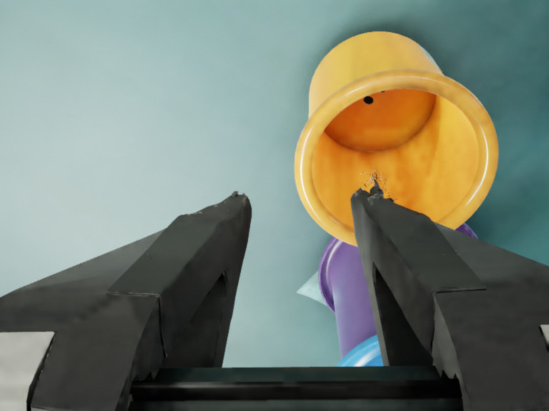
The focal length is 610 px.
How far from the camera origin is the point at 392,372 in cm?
9.0

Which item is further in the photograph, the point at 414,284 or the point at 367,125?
the point at 367,125

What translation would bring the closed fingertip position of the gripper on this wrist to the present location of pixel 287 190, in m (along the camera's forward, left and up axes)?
(0.095, 0.001, 0.006)

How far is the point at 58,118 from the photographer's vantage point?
24.4cm

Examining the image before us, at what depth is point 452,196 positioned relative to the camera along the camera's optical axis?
7.67 inches

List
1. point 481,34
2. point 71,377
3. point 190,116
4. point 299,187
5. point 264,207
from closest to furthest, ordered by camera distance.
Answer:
point 71,377 → point 299,187 → point 481,34 → point 190,116 → point 264,207

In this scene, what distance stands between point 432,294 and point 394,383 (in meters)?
0.014

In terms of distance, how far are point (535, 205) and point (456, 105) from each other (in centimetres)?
11.3

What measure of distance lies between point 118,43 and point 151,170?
54mm

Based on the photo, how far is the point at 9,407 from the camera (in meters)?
0.077

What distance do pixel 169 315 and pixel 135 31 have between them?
0.156 m

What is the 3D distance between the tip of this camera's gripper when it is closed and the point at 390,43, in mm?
71

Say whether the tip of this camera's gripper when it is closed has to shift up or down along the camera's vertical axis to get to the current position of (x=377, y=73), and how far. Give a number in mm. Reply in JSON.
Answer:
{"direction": "up", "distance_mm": 36}

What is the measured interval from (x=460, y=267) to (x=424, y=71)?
83 mm

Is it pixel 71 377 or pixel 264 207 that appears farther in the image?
pixel 264 207

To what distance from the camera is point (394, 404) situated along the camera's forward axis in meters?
0.085

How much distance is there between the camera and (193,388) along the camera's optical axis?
0.301 ft

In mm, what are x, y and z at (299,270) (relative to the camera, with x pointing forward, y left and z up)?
(284, -12, -30)

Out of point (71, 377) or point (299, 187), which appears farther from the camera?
point (299, 187)

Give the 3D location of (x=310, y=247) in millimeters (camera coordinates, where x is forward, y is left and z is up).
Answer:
(277, -16, -19)

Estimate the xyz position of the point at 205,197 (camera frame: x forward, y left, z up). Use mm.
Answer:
(263, 30, 4)

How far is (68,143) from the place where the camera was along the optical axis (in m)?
0.250

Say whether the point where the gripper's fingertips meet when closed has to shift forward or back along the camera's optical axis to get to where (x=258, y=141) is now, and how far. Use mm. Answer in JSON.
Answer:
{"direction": "forward", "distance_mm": 83}

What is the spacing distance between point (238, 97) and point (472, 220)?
11.5cm

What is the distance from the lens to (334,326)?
0.303 metres

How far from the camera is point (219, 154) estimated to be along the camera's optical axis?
252 millimetres

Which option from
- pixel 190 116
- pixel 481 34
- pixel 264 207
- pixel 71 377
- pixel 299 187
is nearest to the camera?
pixel 71 377
